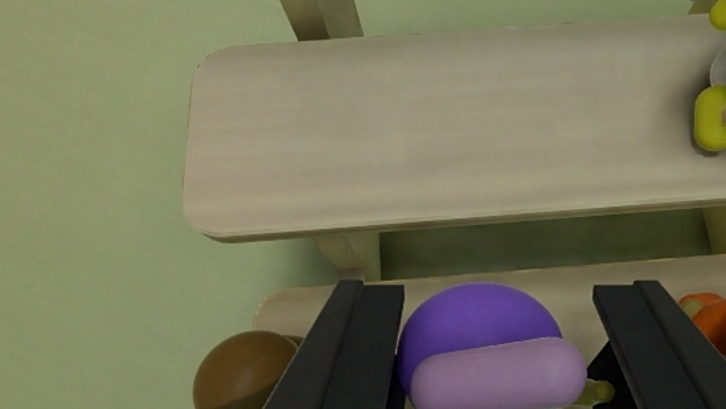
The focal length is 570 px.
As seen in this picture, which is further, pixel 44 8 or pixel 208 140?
pixel 44 8

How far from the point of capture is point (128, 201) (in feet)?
0.844

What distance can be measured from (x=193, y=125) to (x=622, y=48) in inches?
4.32

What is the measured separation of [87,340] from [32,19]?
0.158m

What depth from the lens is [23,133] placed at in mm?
277

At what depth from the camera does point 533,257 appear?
0.721ft

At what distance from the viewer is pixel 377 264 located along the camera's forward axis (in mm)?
221

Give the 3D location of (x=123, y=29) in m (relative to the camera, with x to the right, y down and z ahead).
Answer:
(-0.108, -0.081, 0.288)

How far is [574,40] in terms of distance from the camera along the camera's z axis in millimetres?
140

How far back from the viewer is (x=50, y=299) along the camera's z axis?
248mm

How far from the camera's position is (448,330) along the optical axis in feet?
0.316

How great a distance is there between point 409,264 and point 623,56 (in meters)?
0.120

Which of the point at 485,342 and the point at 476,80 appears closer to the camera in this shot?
the point at 485,342

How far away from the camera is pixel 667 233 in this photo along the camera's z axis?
0.213 m

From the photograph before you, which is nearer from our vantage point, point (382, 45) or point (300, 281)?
point (382, 45)

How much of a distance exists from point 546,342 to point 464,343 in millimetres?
19

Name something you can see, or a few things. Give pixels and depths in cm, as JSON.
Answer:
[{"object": "purple hooded animal figurine", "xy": [480, 339], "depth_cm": 9.4}]

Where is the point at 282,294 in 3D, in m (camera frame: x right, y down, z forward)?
(-0.023, 0.028, 0.184)
